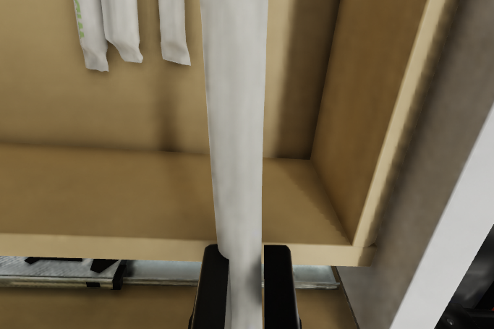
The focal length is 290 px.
> What is the projected distance from the fingertips to the white wrapped straw located at column 89, row 27 along the approach direction?
Roughly 3.9 inches.
> Compared with the jaws, is the white wrapped straw located at column 89, row 27 on the left or the right?
Left.
> To line the tool tip up with the white wrapped straw located at column 89, row 27, do you move up or down in the image?
Up.
